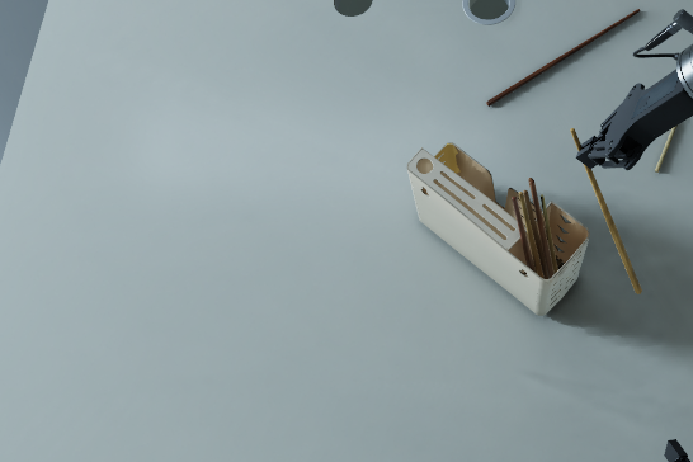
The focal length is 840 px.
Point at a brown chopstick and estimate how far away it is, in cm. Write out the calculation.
Position in the image: (493, 99)
Endpoints: (487, 104), (639, 9)
Apparent span = √((639 − 487)² + (104 − 9)²) = 179 px
Real span ≈ 25.0 cm
Distance from the camera = focal length × real span ÷ apparent span = 840 × 25.0 ÷ 179 = 117.3 cm
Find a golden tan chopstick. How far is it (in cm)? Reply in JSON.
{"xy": [612, 230], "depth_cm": 84.1}
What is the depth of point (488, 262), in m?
1.003
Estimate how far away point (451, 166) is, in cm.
107.2
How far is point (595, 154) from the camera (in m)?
0.743
